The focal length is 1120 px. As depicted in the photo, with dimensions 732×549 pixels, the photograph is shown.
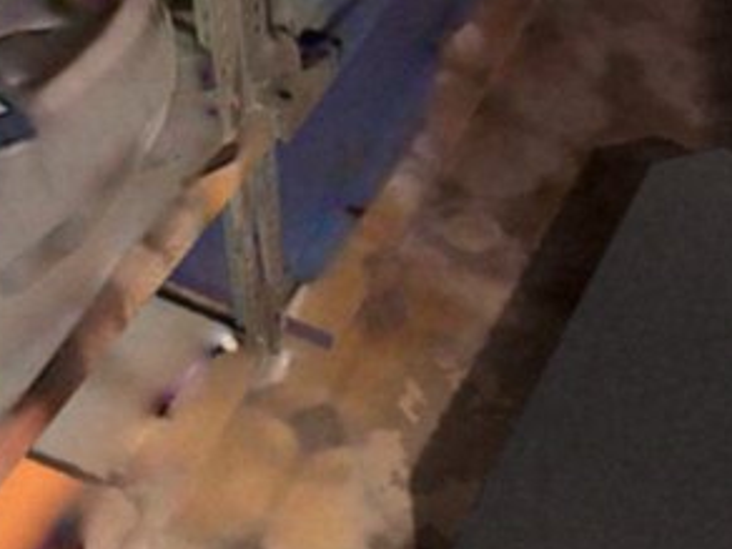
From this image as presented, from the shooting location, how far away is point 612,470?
92.6 cm

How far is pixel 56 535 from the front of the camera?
1.015 meters

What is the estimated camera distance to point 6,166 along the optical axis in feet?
2.176

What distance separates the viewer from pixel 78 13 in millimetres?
750

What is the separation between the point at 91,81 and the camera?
72.0 cm

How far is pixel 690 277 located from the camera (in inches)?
41.34

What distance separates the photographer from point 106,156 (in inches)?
28.87

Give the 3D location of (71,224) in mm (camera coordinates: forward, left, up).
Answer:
(722, 177, 28)

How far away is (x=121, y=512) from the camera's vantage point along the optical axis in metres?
1.031

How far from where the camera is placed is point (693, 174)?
1127 mm

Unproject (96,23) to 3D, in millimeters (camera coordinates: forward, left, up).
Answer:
(746, 163, 152)

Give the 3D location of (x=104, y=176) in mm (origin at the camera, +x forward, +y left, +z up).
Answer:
(734, 159, 58)
